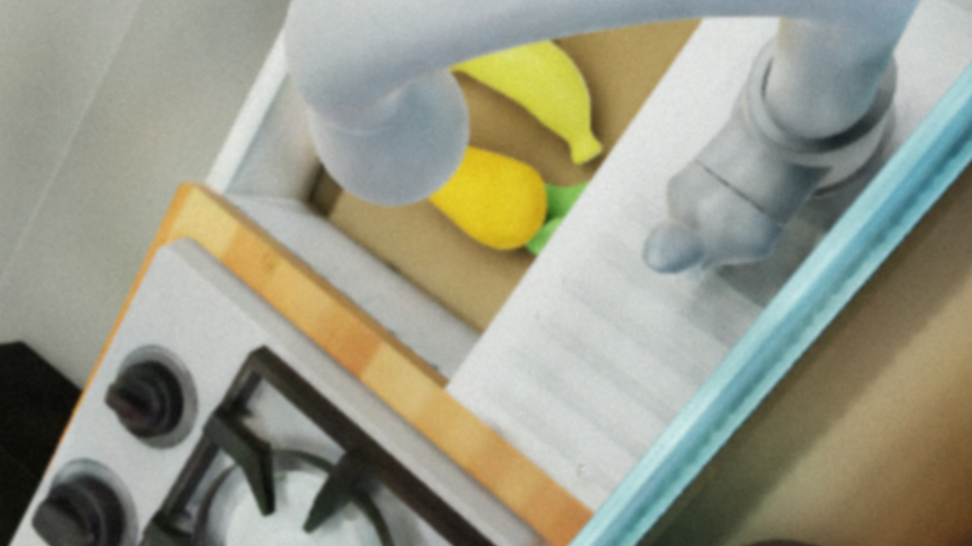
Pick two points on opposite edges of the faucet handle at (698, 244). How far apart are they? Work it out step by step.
Actual size ≈ 3.0 cm
Edges: (674, 277), (737, 193)
Size in the image = √((737 − 674)² + (277 − 193)²) = 105 px
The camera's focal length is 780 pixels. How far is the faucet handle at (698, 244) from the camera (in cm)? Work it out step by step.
Depth = focal length × actual size / size in the image = 780 × 3.0 / 105 = 22.3 cm
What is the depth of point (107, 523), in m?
0.38
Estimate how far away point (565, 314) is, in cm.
30.6
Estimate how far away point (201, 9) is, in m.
1.02
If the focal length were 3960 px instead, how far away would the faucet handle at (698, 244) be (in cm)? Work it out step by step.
Depth = focal length × actual size / size in the image = 3960 × 3.0 / 105 = 113.1 cm
